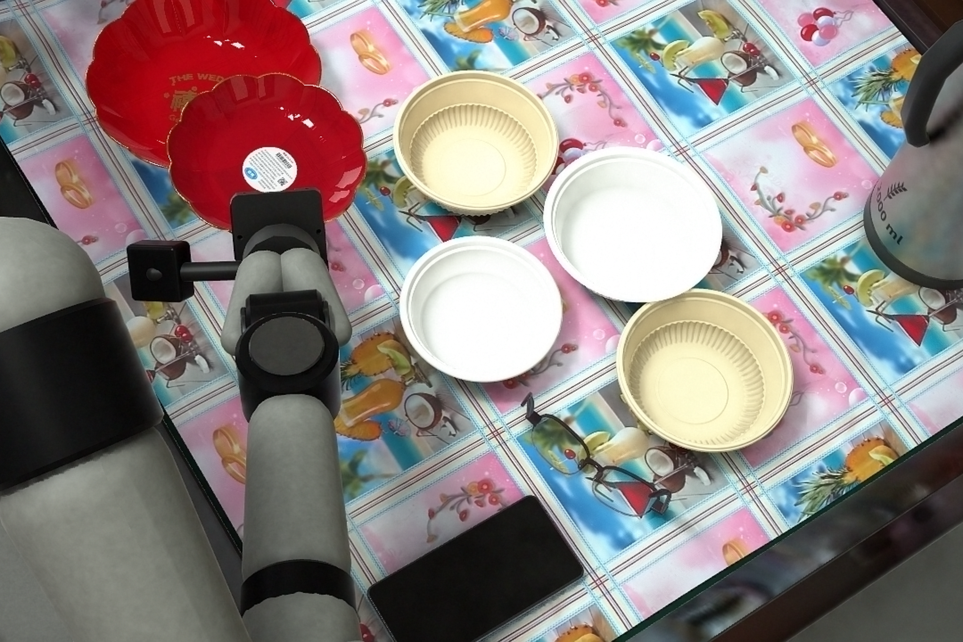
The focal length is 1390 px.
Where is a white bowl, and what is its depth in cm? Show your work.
Pixel: (633, 253)
Edge pixels: (543, 224), (721, 224)
Span in pixels = 721 - 543 = 178 px
Actual span ≈ 15.3 cm
Depth = focal length · actual span / span in pixels = 1390 · 15.3 / 178 = 119.5 cm
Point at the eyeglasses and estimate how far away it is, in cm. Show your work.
Pixel: (562, 437)
Edge pixels: (526, 419), (661, 515)
Span in pixels = √((661 - 526)² + (515 - 419)²) = 166 px
Actual span ≈ 13.5 cm
Depth = focal length · actual span / span in pixels = 1390 · 13.5 / 166 = 113.0 cm
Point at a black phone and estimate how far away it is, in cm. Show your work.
Pixel: (513, 539)
Edge pixels: (388, 634), (561, 534)
Span in pixels = √((561 - 388)² + (634 - 534)²) = 200 px
Actual span ≈ 15.8 cm
Depth = focal length · actual span / span in pixels = 1390 · 15.8 / 200 = 109.8 cm
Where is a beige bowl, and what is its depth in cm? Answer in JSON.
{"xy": [465, 119], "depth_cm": 128.4}
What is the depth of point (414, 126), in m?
1.251
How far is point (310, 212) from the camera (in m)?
1.009
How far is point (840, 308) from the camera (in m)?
1.229
